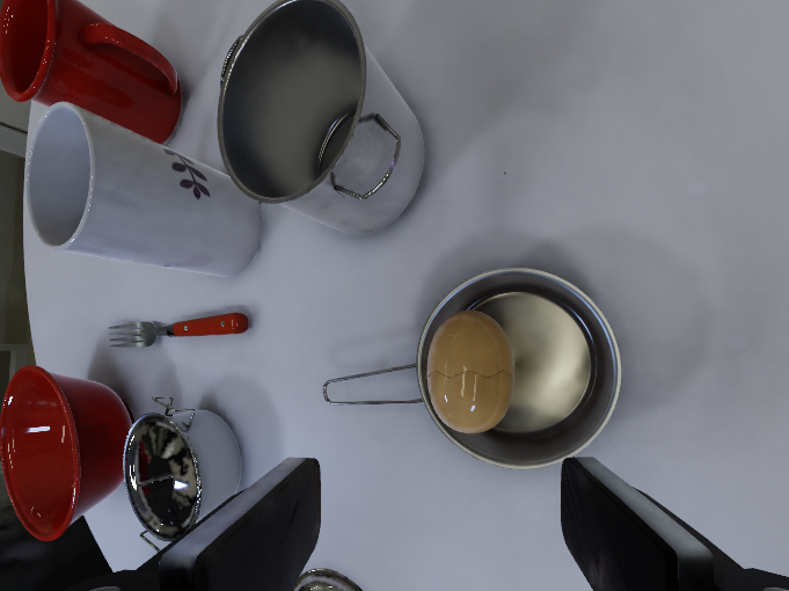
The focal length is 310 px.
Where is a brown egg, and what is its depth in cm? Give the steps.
Location: (486, 350)
Edges: (430, 343), (509, 343)
Apparent span = 509 − 430 = 79 px
Real span ≈ 3.9 cm
Distance = focal length × real span ÷ apparent span = 310 × 3.9 ÷ 79 = 15.3 cm
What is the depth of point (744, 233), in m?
0.139
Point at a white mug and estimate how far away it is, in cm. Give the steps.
Location: (80, 194)
Edges: (114, 259), (165, 147)
Apparent span = √((165 − 114)² + (259 − 147)²) = 123 px
Real span ≈ 7.8 cm
Distance = focal length × real span ÷ apparent span = 310 × 7.8 ÷ 123 = 19.7 cm
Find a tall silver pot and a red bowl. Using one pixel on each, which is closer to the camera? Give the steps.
Tall silver pot: at (324, 143), depth ≈ 22.3 cm
Red bowl: at (66, 454), depth ≈ 34.7 cm
Compare the depths: 22.3 < 34.7
Closer: tall silver pot
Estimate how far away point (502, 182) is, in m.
0.178
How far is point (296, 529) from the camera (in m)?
0.064
